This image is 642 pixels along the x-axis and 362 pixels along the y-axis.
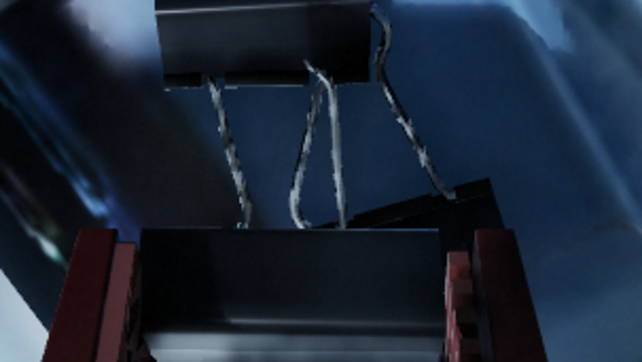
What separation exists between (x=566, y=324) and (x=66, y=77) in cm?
9.6

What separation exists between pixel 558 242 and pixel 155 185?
0.228ft

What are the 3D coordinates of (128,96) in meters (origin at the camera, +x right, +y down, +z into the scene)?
(-0.032, -0.014, 0.220)

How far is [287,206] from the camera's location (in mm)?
227

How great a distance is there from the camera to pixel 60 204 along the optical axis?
0.23 metres

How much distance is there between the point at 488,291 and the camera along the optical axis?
13.0 centimetres

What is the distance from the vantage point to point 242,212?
22.2 cm

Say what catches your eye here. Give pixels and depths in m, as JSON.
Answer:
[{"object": "binder clip", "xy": [304, 288], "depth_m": 0.140}]

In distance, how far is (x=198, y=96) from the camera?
0.721 feet

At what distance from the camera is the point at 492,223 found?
221 millimetres

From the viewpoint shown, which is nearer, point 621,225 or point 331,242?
point 331,242

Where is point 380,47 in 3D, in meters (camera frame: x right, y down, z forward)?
(0.010, -0.022, 0.215)

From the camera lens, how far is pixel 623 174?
0.665ft

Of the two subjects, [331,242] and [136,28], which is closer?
[331,242]

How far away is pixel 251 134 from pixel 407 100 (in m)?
0.03

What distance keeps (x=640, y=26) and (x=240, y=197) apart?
0.10 meters

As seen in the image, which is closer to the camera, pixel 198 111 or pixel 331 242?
pixel 331 242

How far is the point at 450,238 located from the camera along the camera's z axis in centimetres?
22.1
